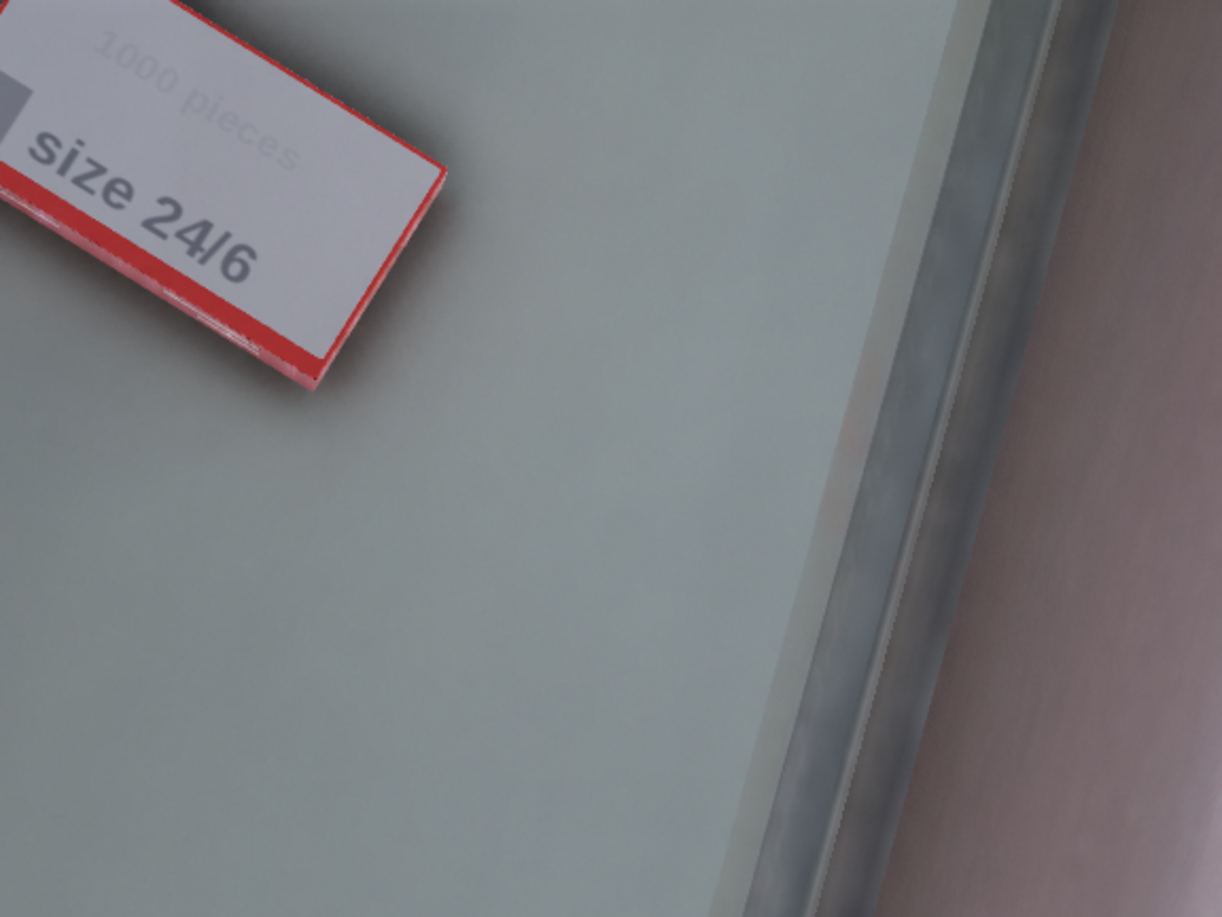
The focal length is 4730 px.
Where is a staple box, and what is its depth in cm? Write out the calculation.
Pixel: (249, 213)
Edges: (113, 267), (250, 46)
Span in the image = sqrt((250 - 113)**2 + (267 - 46)**2) = 260 px
Physical span ~ 3.8 cm
Distance from the camera = focal length * physical span / span in the image = 4730 * 3.8 / 260 = 69.1 cm
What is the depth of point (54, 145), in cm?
69.9
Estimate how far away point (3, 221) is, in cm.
71.2
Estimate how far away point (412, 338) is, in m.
0.71
